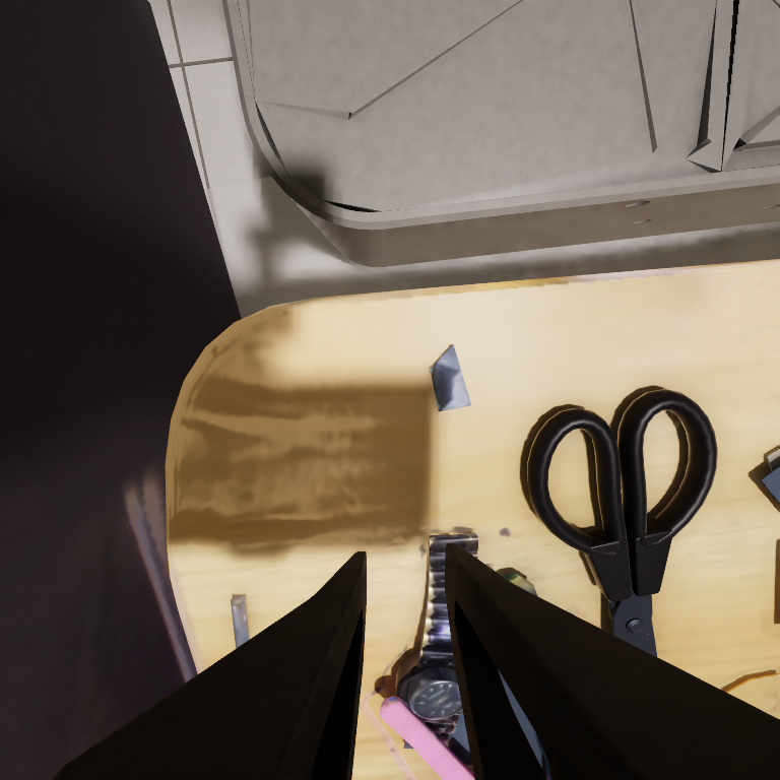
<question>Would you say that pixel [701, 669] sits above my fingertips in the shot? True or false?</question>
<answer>False.</answer>
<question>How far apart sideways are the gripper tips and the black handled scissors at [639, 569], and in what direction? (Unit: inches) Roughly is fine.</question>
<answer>4 in to the right, more or less.</answer>
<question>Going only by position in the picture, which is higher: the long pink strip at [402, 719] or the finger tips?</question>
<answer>In the picture, the finger tips appear higher than the long pink strip at [402, 719].</answer>
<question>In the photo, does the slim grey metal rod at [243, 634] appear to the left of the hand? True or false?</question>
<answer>true</answer>
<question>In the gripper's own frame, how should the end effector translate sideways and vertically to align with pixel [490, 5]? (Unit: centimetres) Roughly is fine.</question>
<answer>It's 3 cm to the right and 18 cm up.</answer>
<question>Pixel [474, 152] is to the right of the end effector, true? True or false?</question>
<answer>true</answer>
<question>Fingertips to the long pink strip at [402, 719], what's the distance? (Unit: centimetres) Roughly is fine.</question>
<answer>roughly 10 cm</answer>
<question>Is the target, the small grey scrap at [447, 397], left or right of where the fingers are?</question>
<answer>Right, I think.</answer>
